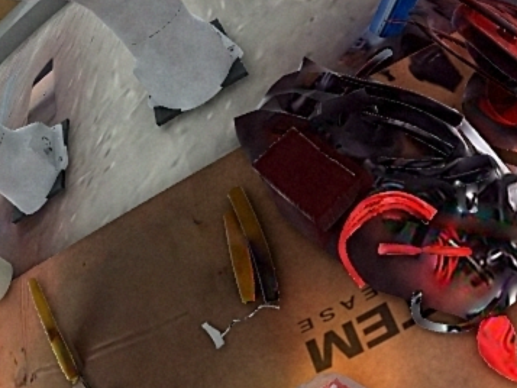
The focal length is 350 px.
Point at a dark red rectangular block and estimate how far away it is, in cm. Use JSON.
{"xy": [297, 158], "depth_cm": 33.5}
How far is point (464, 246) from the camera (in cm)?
25.8
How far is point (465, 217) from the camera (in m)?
0.27
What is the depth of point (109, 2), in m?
0.38
